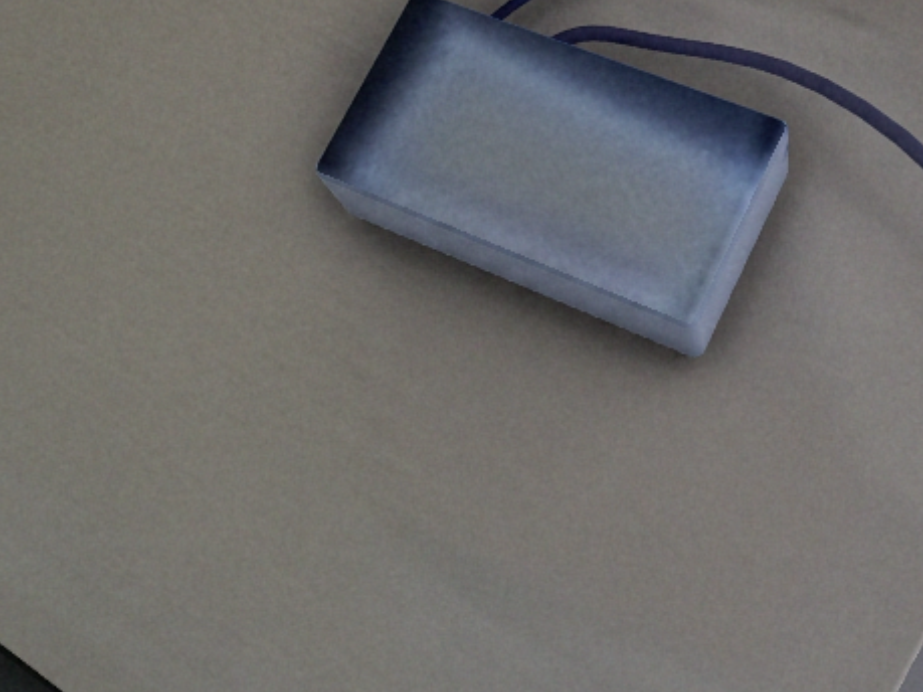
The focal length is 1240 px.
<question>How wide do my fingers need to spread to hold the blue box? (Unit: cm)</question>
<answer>6.2 cm</answer>
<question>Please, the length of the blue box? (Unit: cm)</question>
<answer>10.9 cm</answer>
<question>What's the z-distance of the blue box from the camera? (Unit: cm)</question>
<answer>30.1 cm</answer>
